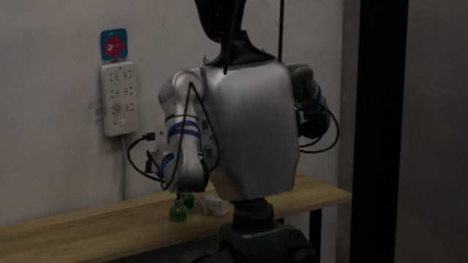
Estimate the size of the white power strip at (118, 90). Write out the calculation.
Physical size ~ 18.1 cm
Endpoints: (117, 62), (121, 134)
Apparent size = sqrt((121 - 117)**2 + (134 - 62)**2) = 72 px
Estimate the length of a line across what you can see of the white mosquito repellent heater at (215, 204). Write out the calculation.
Physical size ~ 7.5 cm
Endpoints: (198, 204), (227, 204)
Apparent size = 227 - 198 = 29 px
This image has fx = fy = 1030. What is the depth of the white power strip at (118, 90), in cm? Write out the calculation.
Distance = focal length * physical size / apparent size = 1030 * 18.1 / 72 = 258.9 cm
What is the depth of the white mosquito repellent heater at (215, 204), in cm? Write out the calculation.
Distance = focal length * physical size / apparent size = 1030 * 7.5 / 29 = 266.4 cm
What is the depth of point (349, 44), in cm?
294.2
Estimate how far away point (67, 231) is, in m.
2.399
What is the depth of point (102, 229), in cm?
242.0
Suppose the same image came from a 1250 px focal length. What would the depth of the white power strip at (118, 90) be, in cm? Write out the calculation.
Distance = focal length * physical size / apparent size = 1250 * 18.1 / 72 = 314.2 cm
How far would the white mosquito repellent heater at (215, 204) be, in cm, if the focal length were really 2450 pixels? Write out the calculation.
Distance = focal length * physical size / apparent size = 2450 * 7.5 / 29 = 633.6 cm
